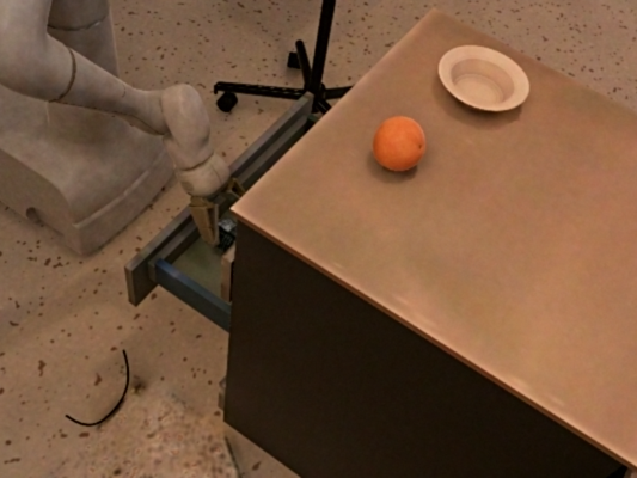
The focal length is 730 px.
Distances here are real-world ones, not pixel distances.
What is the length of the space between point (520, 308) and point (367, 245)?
22.6 centimetres

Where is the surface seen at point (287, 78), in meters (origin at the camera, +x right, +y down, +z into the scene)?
(-0.102, -0.529, 2.405)

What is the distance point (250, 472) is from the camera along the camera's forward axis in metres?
1.641

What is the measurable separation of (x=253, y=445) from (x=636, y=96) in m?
1.856

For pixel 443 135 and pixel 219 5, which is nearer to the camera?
pixel 443 135

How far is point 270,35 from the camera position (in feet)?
8.266

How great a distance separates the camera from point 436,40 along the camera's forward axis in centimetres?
130.8

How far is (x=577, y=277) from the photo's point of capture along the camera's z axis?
1038 millimetres

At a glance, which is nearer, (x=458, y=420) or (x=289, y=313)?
(x=458, y=420)

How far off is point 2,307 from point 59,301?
0.130 metres

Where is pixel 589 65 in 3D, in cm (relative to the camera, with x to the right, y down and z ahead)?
(99.3, -63.6, 265.9)

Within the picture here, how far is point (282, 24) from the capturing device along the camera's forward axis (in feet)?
8.403

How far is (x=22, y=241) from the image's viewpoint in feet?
6.271

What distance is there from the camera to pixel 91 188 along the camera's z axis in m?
1.771

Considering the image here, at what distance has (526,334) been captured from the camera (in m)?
0.971

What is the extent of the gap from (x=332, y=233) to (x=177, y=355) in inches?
34.97

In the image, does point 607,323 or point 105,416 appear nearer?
point 607,323
